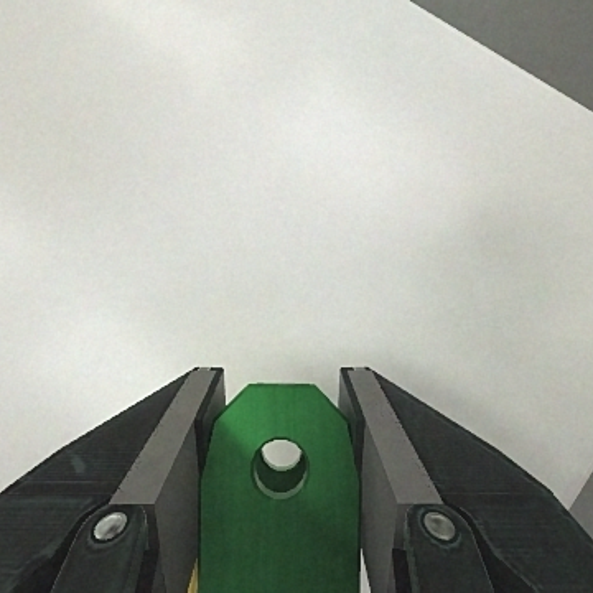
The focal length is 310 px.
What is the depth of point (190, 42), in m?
0.18
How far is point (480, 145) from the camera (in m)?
0.16
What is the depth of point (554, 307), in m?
0.13
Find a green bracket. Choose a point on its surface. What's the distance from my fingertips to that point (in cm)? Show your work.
Where the fingertips would meet: pixel (281, 419), depth ≈ 7.8 cm
Green bracket: pixel (272, 546), depth ≈ 5.7 cm
Forward = object depth − fingertip depth = 5.7 − 7.8 = -2.1 cm
Right of the fingertips ≈ -0.1 cm
Down from the fingertips ≈ 1.5 cm
Distance = √(forward² + right² + down²) = √((-2.1)² + (-0.1)² + 1.5²) = 2.6 cm
